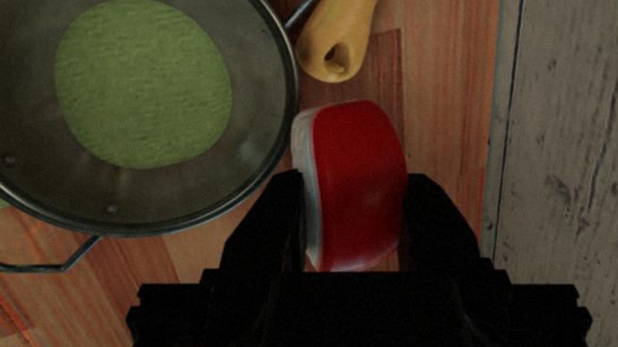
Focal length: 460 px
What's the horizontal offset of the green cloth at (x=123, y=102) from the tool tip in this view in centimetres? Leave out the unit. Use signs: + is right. -7.9
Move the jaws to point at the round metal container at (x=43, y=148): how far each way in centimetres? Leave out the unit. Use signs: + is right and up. -10.0, +1.0
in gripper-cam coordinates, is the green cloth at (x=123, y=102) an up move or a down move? up
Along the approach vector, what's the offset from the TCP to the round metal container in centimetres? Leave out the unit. 1.5
